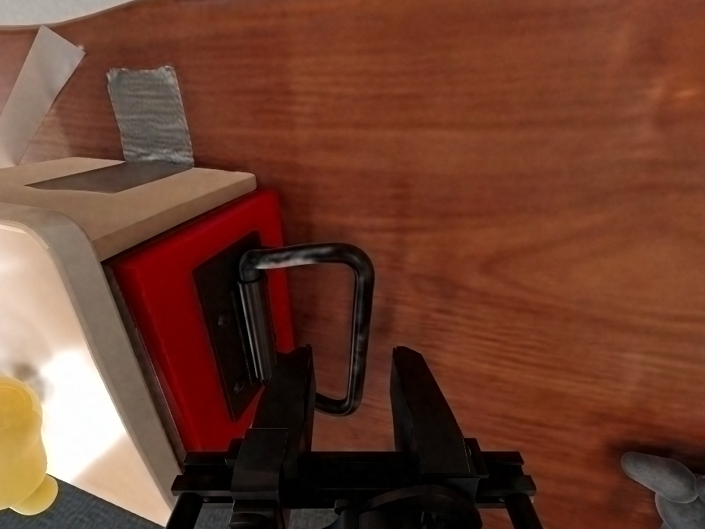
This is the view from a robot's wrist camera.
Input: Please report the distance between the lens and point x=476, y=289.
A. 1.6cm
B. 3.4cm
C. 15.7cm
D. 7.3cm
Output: C
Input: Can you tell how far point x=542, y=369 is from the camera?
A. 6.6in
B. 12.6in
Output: A
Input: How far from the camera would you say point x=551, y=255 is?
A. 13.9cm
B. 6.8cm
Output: A
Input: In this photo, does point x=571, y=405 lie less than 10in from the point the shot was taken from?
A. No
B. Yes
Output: B
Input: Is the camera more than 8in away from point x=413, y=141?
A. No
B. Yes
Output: A
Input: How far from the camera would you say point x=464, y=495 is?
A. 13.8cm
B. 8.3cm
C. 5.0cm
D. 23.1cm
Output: B
